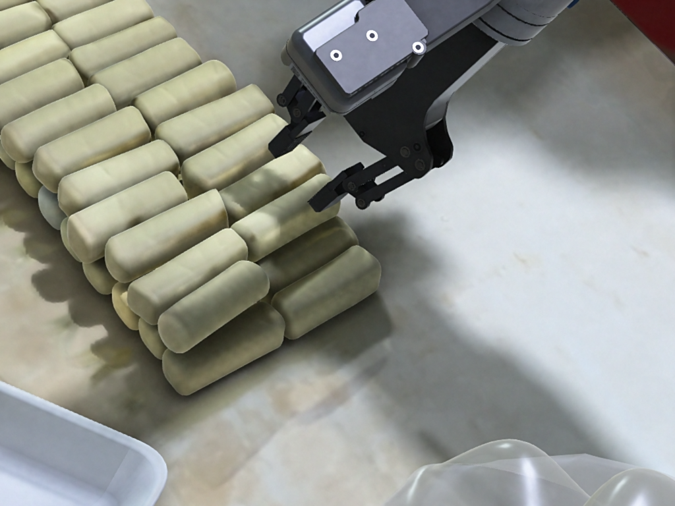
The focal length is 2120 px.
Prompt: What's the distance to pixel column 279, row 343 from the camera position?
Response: 111.6 cm

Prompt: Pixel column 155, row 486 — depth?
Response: 102.8 cm

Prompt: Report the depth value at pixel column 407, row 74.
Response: 104.4 cm

